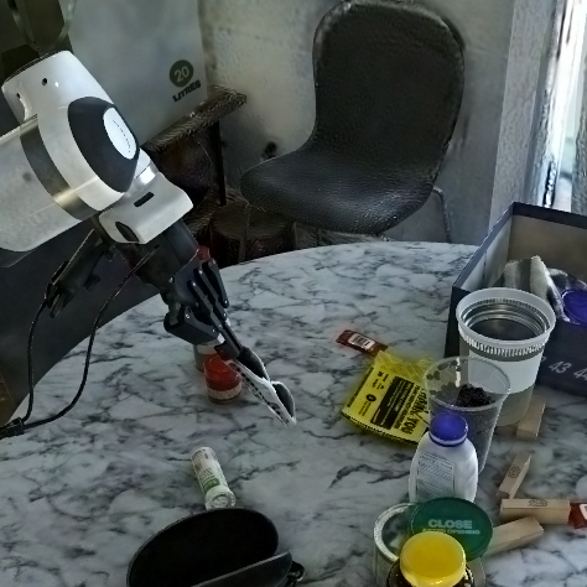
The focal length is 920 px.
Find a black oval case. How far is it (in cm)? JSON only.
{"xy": [232, 576], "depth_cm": 88.7}
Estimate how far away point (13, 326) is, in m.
1.78
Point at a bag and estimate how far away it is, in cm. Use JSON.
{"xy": [150, 22], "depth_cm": 226.7}
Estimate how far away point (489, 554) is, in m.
1.00
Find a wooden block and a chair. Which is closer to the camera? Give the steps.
Wooden block: at (547, 509), depth ≈ 102.0 cm
Chair: at (354, 191), depth ≈ 231.3 cm
Depths: 102.0 < 231.3
Closer: wooden block
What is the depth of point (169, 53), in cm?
235.3
